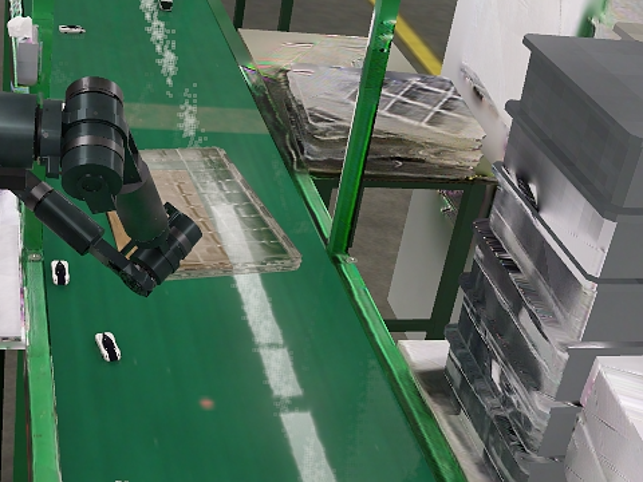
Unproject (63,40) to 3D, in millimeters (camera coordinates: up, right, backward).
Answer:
(579, -745, -3219)

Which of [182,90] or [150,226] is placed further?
[182,90]

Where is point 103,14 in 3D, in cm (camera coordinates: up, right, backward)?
(70.5, -67.6, -346.4)

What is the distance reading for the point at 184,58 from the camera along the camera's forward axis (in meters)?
3.257

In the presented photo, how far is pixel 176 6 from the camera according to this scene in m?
3.638

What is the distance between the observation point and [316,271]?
2.348 m

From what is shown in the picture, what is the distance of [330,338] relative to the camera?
7.030 feet

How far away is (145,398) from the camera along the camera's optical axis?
1.894 meters

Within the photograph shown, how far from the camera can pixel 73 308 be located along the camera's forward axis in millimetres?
2084

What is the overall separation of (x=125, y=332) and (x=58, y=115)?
0.768 metres

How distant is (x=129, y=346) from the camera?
2013 millimetres

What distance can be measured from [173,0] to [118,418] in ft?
7.030

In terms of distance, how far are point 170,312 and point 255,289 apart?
0.650 feet

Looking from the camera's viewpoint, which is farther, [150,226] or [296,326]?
[296,326]

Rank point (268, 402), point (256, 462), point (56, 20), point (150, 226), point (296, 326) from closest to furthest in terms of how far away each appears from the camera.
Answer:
point (150, 226) < point (256, 462) < point (268, 402) < point (296, 326) < point (56, 20)

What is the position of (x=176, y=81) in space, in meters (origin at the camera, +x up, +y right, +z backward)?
(0.444, -0.404, -3.101)

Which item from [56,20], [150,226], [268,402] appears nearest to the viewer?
[150,226]

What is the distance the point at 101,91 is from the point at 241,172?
1.293 m

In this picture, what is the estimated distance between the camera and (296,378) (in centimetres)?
201.5

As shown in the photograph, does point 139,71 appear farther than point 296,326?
Yes

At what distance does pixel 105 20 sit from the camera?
3415 mm

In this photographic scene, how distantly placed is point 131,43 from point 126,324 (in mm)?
1440

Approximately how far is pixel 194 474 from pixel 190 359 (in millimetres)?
301
